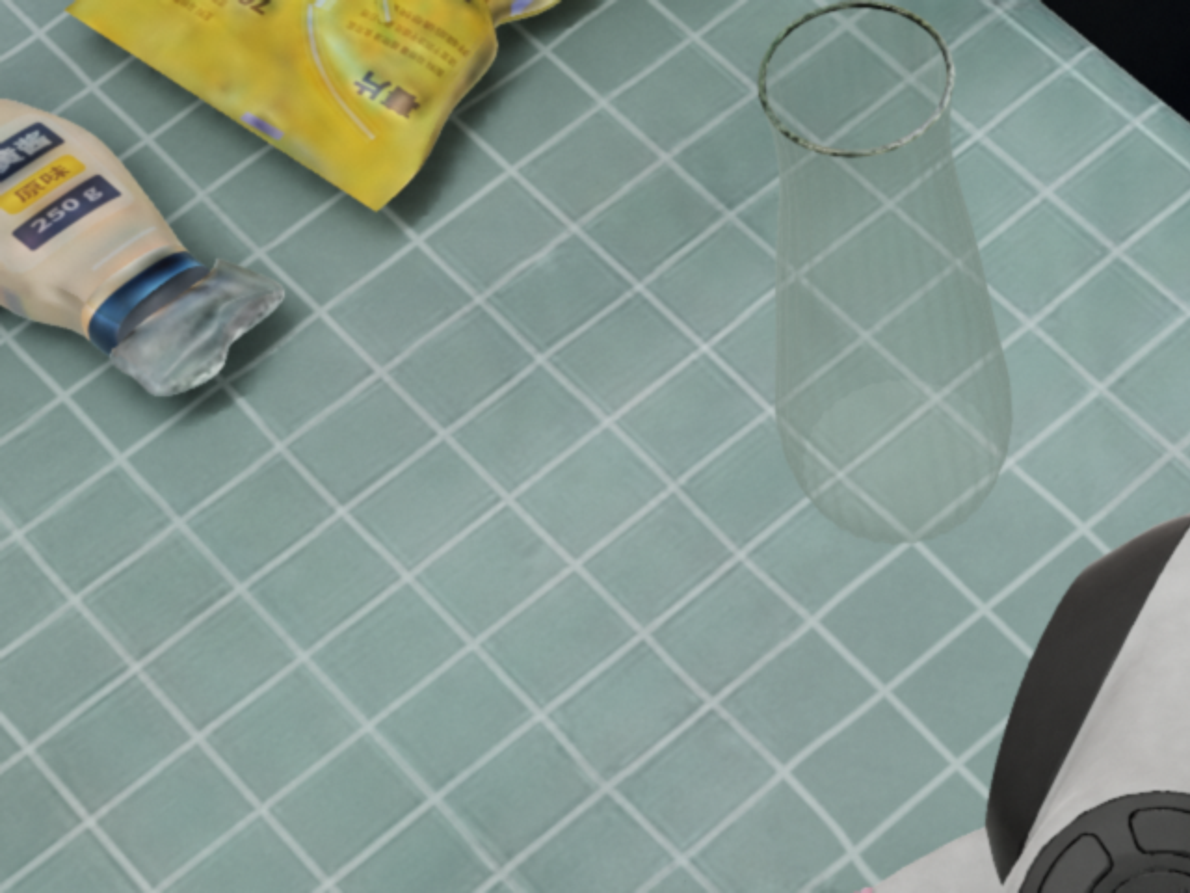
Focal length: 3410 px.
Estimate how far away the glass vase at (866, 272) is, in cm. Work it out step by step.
Actual span ≈ 7.0 cm
Opposite edges: (775, 279), (981, 265)
Span in pixels = √((981 - 775)² + (279 - 265)²) = 206 px
Depth = focal length · actual span / span in pixels = 3410 · 7.0 / 206 = 115.9 cm
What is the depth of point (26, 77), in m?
1.412
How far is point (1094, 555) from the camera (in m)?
1.242
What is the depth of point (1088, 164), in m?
1.337
